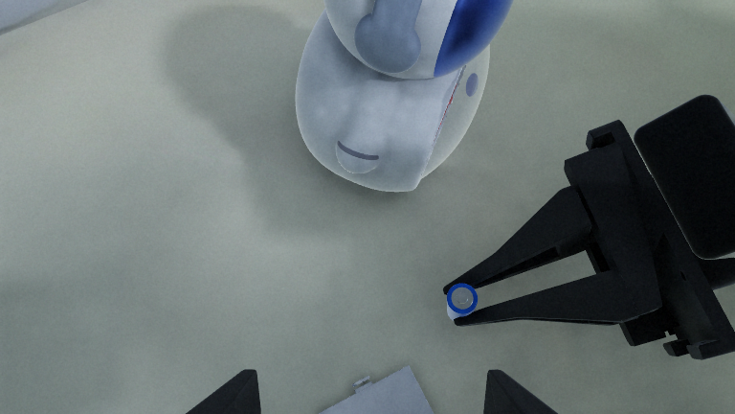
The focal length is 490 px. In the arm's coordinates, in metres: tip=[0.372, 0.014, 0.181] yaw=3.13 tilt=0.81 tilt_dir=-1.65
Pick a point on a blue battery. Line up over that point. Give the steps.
Blue battery: at (457, 295)
Spot straight below the gripper: below the picture
Offset right in the picture ≈ 0.046 m
Offset up in the picture ≈ 0.051 m
Picture right, in the arm's axes = (cos(yaw), sin(yaw)) = (cos(3.13), sin(3.13)) = (-1.000, 0.012)
Picture up, in the arm's axes = (-sin(yaw), cos(yaw)) = (-0.012, -1.000)
Move = offset right × picture right + offset up × picture up = 0.046 × (-1.000, 0.012) + 0.051 × (-0.012, -1.000) = (-0.047, -0.050) m
New position = tip + move = (0.372, 0.014) + (-0.047, -0.050) = (0.325, -0.036) m
Length of the move = √((-0.047)² + (-0.050)²) = 0.069 m
Lined up to begin with (within 0.02 m)? 0.069 ≥ 0.02, so no
